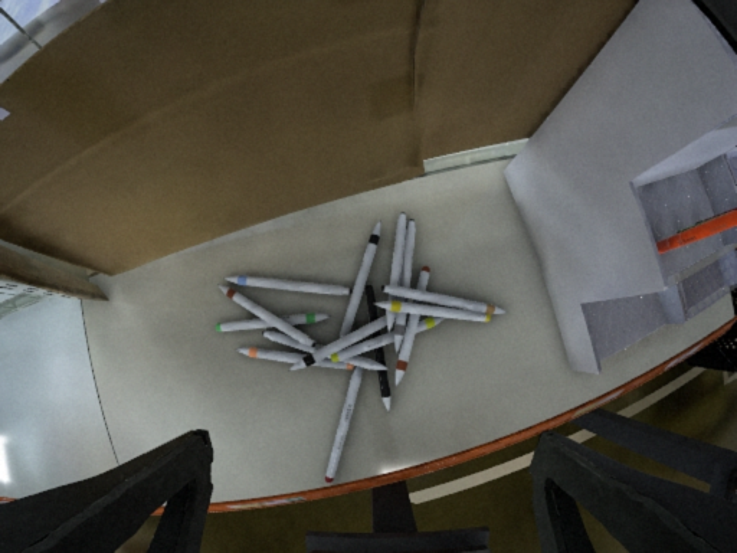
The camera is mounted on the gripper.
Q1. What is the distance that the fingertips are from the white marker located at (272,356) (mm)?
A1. 297 millimetres

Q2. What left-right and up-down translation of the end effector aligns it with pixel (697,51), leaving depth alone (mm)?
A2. Right 168 millimetres / up 147 millimetres

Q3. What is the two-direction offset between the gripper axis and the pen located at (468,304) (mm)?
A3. Right 99 millimetres / down 73 millimetres

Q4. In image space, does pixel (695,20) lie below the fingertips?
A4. No

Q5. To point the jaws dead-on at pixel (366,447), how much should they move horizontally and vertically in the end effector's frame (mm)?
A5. Left 4 millimetres / down 214 millimetres

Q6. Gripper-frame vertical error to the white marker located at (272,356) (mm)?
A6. Down 123 millimetres

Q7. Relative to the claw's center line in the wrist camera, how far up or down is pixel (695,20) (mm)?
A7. Up 163 millimetres

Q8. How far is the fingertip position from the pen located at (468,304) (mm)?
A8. 297 millimetres

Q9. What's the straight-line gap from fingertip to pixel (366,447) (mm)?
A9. 305 millimetres

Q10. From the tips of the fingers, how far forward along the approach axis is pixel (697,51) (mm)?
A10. 77 millimetres

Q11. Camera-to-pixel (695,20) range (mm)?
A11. 105 millimetres

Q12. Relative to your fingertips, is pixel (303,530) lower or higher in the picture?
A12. Lower

